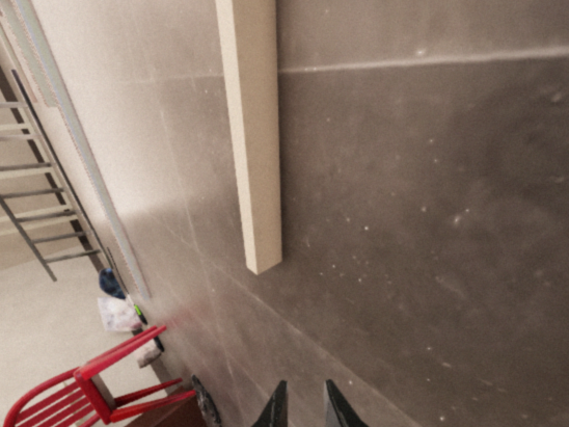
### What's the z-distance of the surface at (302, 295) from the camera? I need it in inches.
12.2 inches

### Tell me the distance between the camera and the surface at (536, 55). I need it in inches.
4.5 inches

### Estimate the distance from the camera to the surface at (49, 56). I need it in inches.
35.4 inches

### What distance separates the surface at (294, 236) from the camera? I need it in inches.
11.2 inches

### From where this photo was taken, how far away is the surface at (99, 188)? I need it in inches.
42.6 inches

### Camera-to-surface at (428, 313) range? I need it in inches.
7.4 inches

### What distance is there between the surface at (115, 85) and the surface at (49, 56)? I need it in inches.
21.3 inches

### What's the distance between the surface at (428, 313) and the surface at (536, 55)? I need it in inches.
6.3 inches

